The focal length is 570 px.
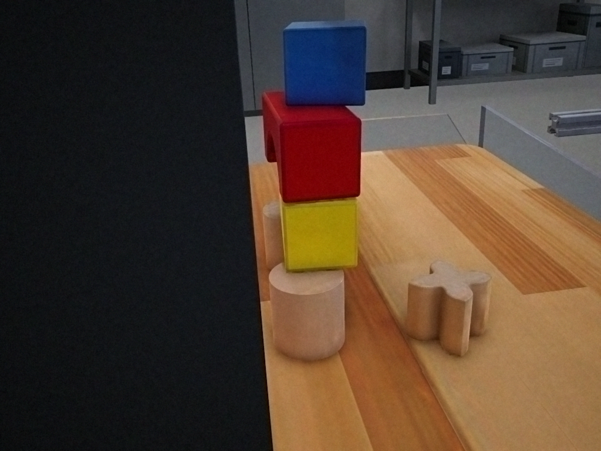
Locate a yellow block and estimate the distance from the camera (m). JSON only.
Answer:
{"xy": [332, 235], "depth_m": 0.217}

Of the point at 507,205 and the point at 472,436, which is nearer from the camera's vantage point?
the point at 472,436

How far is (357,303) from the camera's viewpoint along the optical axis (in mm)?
256

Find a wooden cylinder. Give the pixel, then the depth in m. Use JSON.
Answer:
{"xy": [304, 302], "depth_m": 0.209}

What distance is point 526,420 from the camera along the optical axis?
0.615ft

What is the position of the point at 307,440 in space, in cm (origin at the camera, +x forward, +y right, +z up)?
(18.4, 0.2, -6.9)

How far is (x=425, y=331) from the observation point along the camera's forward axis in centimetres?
22.6

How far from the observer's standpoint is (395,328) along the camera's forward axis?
23.7 cm

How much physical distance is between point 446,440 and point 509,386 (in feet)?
0.121

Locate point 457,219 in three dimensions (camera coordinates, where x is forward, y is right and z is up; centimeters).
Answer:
(33.2, 9.1, 0.3)

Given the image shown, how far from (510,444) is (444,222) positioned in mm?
168

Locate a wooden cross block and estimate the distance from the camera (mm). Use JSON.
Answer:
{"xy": [441, 305], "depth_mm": 220}

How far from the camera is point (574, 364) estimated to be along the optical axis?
21.1cm

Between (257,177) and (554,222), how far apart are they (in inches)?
7.87

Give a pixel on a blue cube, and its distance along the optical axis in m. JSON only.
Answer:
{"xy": [330, 74], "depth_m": 0.215}

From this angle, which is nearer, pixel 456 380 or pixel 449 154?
pixel 456 380

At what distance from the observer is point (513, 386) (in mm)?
202

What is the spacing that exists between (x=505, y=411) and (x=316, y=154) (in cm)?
10.8

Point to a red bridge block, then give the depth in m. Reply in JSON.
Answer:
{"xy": [313, 163], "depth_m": 0.205}

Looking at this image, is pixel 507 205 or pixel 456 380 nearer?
pixel 456 380

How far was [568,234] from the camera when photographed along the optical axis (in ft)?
1.014

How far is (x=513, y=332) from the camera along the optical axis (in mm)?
231
